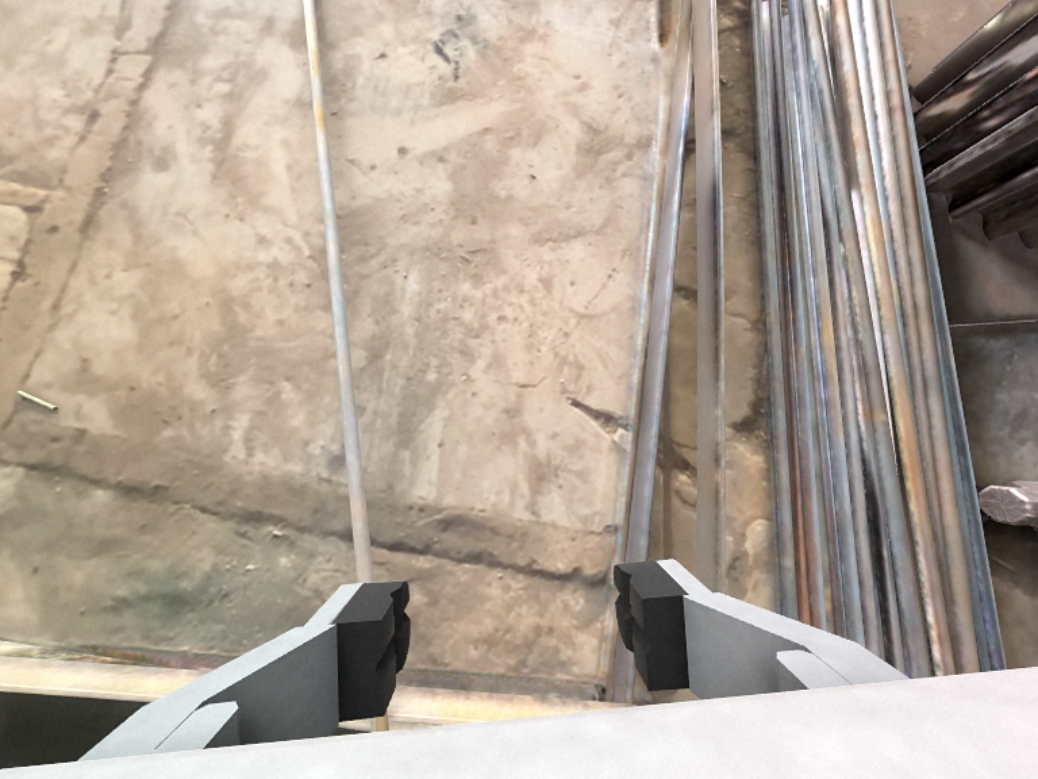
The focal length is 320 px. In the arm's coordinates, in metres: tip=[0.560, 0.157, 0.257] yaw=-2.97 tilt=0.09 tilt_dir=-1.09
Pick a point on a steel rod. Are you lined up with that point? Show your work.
Steel rod: at (815, 606)
Going straight down, the gripper lands at: (514, 475)
Offset right in the picture ≈ 0.262 m
Offset up in the picture ≈ -0.127 m
Picture right, in the arm's axes = (cos(yaw), sin(yaw)) = (cos(-2.97), sin(-2.97)) = (-0.985, -0.171)
Picture up, in the arm's axes = (-sin(yaw), cos(yaw)) = (0.171, -0.985)
Move = offset right * picture right + offset up * picture up = 0.262 * (-0.985, -0.171) + (-0.127) * (0.171, -0.985) = (-0.280, 0.080) m
Goal = tip + move = (0.560, 0.157) + (-0.280, 0.080) = (0.280, 0.237) m
Distance to move = sqrt((-0.280)^2 + 0.080^2) = 0.291 m
Lined up (within 0.02 m)? 0.291 >= 0.02, so no
